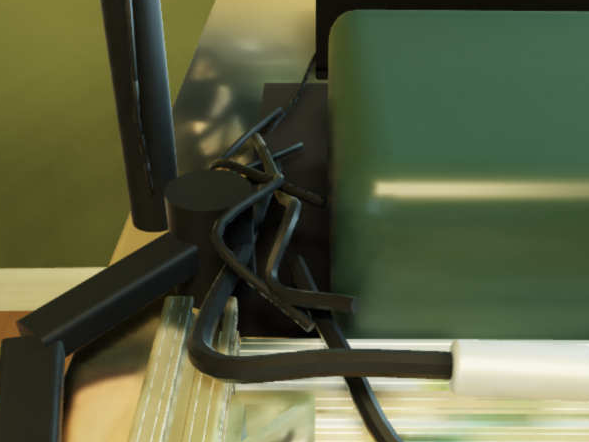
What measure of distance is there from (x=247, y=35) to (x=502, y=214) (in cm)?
61.5

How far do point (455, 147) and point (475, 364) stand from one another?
11.4 cm

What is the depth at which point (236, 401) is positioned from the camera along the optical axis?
13.69 inches

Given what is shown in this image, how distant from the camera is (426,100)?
1.353 feet

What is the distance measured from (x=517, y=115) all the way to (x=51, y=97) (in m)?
1.18

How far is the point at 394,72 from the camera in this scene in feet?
1.47

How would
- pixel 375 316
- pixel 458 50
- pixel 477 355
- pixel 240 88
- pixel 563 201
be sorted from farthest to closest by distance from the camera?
pixel 240 88
pixel 458 50
pixel 375 316
pixel 563 201
pixel 477 355

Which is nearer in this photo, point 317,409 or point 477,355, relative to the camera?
point 477,355

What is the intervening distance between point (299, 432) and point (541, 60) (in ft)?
0.87

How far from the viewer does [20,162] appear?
1493 millimetres

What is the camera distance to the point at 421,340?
14.91 inches

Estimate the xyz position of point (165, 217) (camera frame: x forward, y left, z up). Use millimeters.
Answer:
(536, 88, 2)

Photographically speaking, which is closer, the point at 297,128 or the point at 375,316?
the point at 375,316

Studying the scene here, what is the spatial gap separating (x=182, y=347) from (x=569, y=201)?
193 mm

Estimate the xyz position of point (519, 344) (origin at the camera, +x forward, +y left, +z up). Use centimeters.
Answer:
(29.8, -8.7, -4.8)

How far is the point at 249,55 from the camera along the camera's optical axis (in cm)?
84.7

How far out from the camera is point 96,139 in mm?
1469

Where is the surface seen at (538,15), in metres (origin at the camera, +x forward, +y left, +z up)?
(0.541, -0.168, 0.141)

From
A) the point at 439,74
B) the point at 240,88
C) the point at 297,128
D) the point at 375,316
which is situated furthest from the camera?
the point at 240,88

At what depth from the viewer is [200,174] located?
466 mm

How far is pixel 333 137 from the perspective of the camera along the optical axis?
0.41 metres

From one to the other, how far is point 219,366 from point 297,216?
0.376ft

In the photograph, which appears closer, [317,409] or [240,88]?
[317,409]
